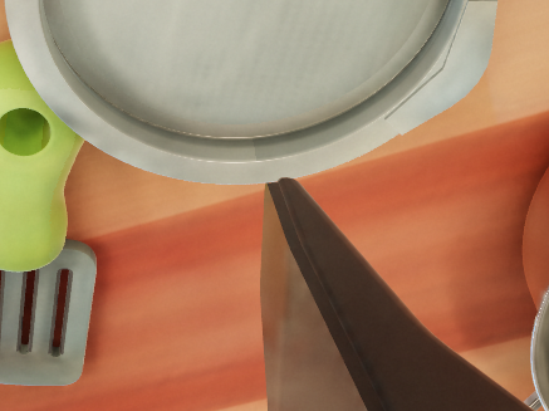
Q: how far are the fingertips from the surface at (4, 277)? I estimate 12.8cm.
Fingertips to the surface at (547, 262), what's the distance? That's about 13.3cm.
